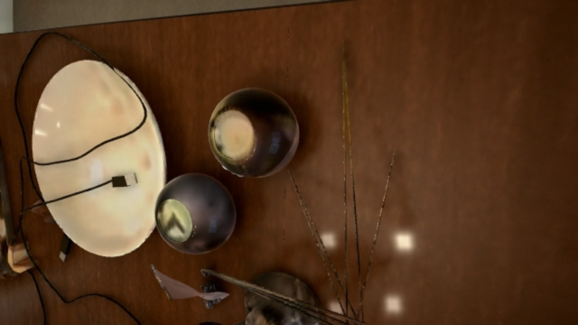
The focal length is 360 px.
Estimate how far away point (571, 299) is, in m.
0.252
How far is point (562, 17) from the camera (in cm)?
23.3
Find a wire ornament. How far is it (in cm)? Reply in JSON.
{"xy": [260, 292], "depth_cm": 19.8}
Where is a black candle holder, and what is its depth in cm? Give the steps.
Position in the image: (202, 219)
Edges: (154, 213), (235, 213)
Apparent size = 235 - 154 = 81 px
True size: about 7.5 cm
Distance = focal length * true size / apparent size = 360 * 7.5 / 81 = 33.3 cm
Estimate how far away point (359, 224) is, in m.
0.312
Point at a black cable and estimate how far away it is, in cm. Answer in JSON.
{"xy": [128, 181], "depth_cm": 41.3}
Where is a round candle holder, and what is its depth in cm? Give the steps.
Position in the image: (244, 121)
Edges: (208, 132), (298, 132)
Apparent size = 298 - 208 = 90 px
True size: about 7.4 cm
Distance = focal length * true size / apparent size = 360 * 7.4 / 90 = 29.6 cm
